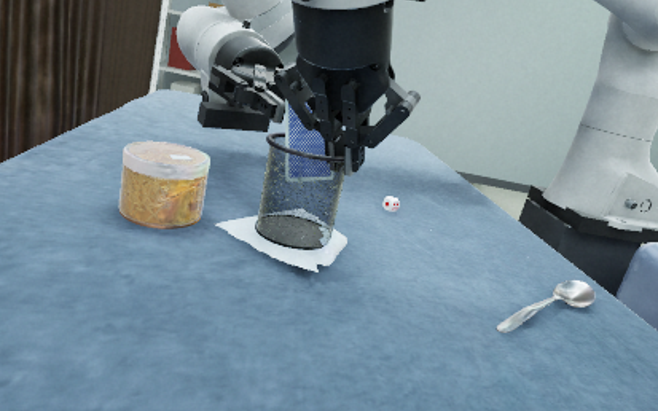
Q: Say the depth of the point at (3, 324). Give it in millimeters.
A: Approximately 280 millimetres.
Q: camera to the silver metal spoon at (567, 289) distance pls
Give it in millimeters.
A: The silver metal spoon at (567, 289) sits about 503 millimetres away.
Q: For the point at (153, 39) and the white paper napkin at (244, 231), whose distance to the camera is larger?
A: I think the point at (153, 39).
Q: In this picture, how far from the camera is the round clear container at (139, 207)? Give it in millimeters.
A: That's 433 millimetres.
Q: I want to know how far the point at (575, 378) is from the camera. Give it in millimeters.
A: It's 363 millimetres away.
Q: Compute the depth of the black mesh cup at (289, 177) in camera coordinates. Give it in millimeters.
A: It's roughly 435 millimetres from the lens.
